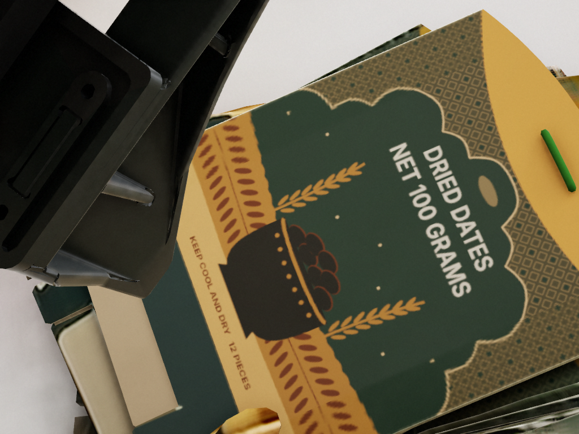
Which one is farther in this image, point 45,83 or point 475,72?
point 475,72

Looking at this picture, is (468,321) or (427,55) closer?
(468,321)

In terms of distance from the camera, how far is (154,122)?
35.6 cm

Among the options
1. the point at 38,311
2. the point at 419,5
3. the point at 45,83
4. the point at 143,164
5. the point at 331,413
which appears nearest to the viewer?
the point at 45,83

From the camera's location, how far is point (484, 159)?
2.025 ft

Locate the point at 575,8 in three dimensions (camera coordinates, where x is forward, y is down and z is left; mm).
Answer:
(732, -96, -131)

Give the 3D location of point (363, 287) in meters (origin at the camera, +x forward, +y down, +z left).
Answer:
(0.608, 0.027, -0.028)

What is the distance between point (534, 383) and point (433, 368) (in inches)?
1.47

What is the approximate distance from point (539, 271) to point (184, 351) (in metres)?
0.14

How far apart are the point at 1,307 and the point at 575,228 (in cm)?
24.6

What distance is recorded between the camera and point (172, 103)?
356 millimetres

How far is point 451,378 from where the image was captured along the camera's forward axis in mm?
587

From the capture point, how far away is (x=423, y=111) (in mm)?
631

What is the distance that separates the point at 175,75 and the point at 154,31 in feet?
0.04

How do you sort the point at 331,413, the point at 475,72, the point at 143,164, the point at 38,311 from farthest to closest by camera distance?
1. the point at 38,311
2. the point at 475,72
3. the point at 331,413
4. the point at 143,164

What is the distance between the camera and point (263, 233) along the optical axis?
0.62 meters

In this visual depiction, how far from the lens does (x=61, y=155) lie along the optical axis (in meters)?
0.32

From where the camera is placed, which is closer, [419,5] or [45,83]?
[45,83]

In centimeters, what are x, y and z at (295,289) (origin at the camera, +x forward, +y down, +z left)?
(61.4, 2.8, -0.2)

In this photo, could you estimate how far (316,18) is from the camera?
749 mm

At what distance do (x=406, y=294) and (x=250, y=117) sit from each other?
102 mm

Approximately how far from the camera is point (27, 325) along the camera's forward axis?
0.67 metres

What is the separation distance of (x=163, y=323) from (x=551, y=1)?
249mm
